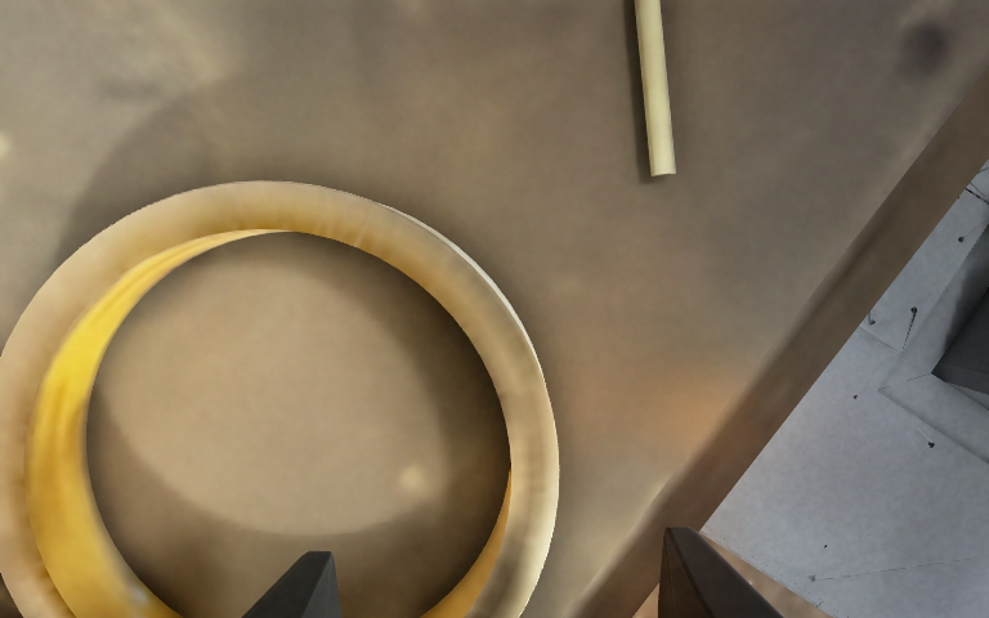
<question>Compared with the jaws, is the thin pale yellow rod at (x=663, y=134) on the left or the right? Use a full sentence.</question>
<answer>From the hand's current position, the thin pale yellow rod at (x=663, y=134) is to the right.</answer>
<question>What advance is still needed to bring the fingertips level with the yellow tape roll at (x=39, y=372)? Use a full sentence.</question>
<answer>The remaining forward travel before the fingers are even with the yellow tape roll at (x=39, y=372) is 41 mm.</answer>
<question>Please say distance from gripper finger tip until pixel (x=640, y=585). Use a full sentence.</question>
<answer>From the end effector fingertips to pixel (x=640, y=585) it is 73 mm.</answer>
